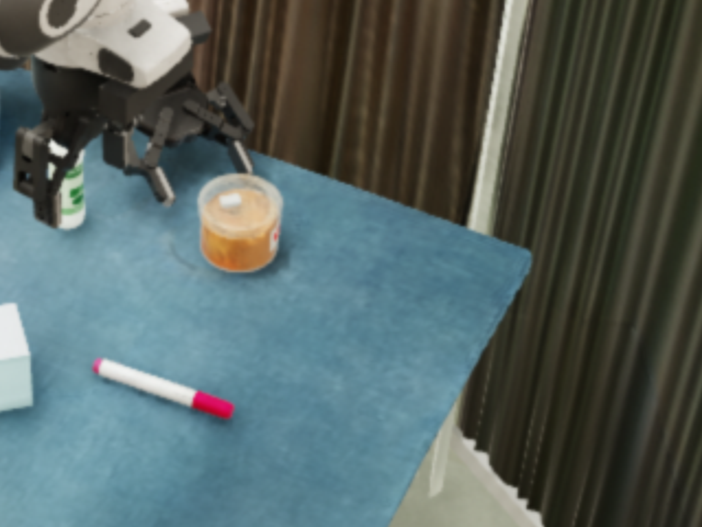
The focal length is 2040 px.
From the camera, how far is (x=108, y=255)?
206.1cm

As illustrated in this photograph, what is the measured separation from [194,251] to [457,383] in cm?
31.0

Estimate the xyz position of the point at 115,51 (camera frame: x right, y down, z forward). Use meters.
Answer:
(-0.176, -0.158, 1.517)

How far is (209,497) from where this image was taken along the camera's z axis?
6.053 ft

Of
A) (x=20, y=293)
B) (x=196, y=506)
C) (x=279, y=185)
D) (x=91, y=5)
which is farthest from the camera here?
(x=279, y=185)

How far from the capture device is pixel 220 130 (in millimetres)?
2116

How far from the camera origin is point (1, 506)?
1820mm

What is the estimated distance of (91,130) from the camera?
161.4 cm

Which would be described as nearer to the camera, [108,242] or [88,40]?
[88,40]

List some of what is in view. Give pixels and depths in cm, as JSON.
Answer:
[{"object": "clear jar", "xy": [244, 253], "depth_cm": 203.3}, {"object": "blue cube", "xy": [3, 356], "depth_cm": 185.5}, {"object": "white rod", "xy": [137, 380], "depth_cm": 192.2}]

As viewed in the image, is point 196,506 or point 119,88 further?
point 196,506

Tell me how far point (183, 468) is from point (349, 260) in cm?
32.6

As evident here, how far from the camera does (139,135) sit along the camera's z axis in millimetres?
2199

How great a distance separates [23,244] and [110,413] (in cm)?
24.7

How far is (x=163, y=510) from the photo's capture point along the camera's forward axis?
183.0 centimetres

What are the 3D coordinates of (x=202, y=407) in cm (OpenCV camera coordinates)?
(-13.9, 13.5, 190.8)

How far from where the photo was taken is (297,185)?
215.9cm

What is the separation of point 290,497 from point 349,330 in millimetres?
222
